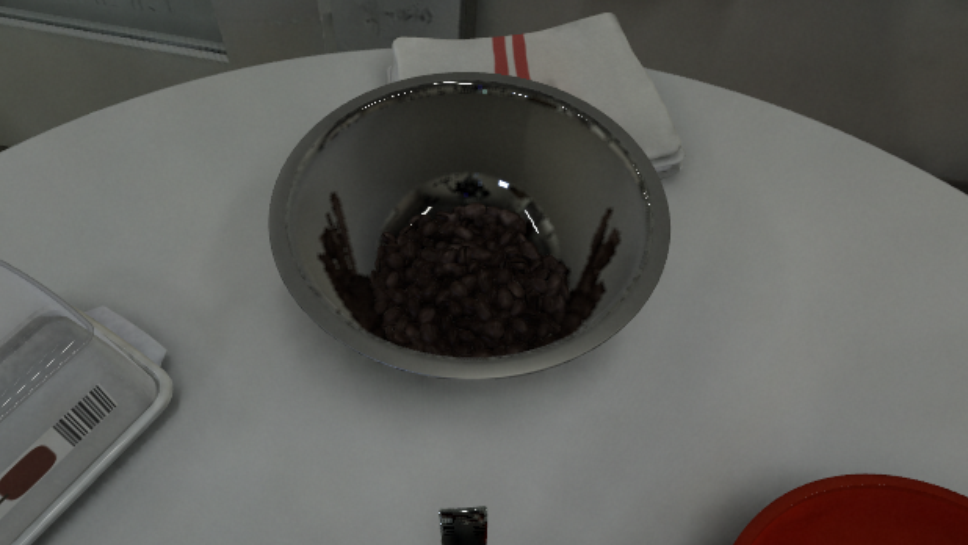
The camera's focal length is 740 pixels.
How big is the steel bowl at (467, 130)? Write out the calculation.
True size ≈ 19.8 cm
Edges: (267, 226), (670, 226)
Size in pixels = 670 - 267 = 403 px
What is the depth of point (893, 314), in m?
0.426
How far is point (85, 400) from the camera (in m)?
0.334
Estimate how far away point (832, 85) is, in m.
1.239
